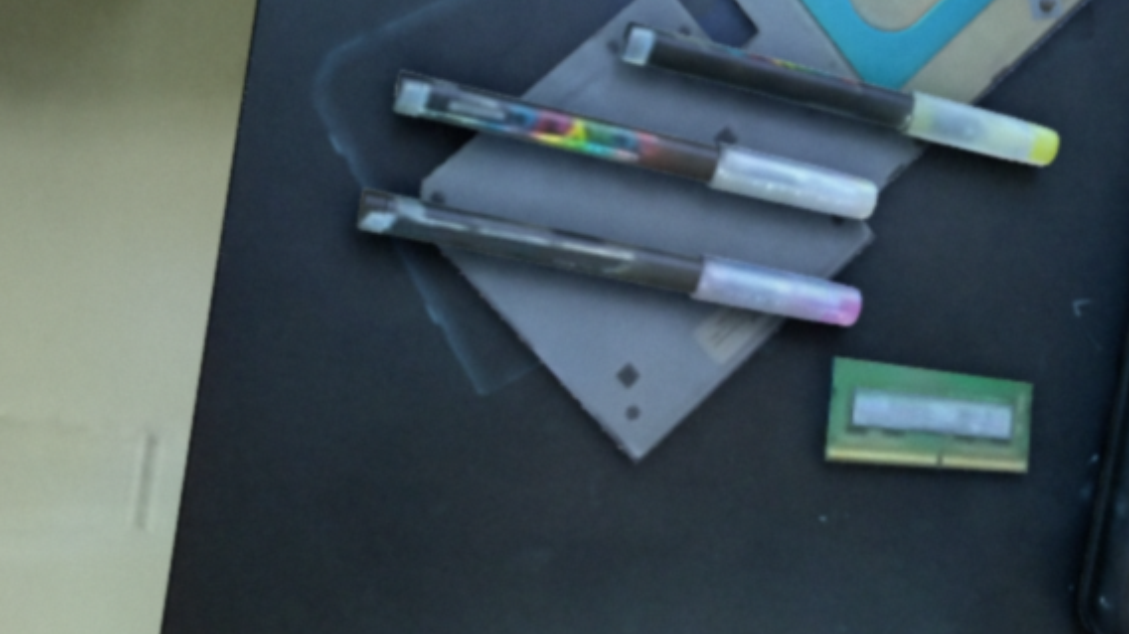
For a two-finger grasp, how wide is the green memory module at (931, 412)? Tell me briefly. I'd estimate 0.030 m.
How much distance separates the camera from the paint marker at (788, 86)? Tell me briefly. Depth: 0.356 m.
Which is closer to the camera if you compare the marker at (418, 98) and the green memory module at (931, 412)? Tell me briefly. Going with the marker.
